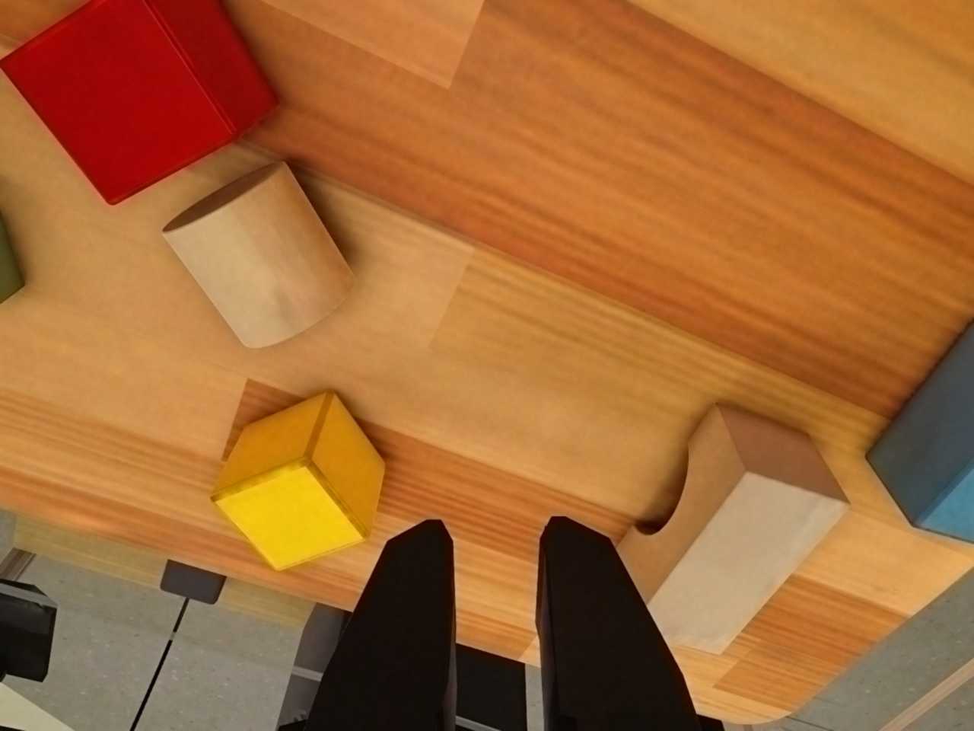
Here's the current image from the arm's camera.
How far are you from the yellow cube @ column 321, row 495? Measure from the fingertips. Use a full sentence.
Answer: The gap between the jaw tips and the yellow cube @ column 321, row 495 is about 6 centimeters.
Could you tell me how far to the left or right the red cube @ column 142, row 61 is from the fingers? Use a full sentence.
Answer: The lateral move that lines the hand up with the red cube @ column 142, row 61 is 6 centimeters left.
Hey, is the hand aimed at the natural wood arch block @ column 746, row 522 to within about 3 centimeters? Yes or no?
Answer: No.
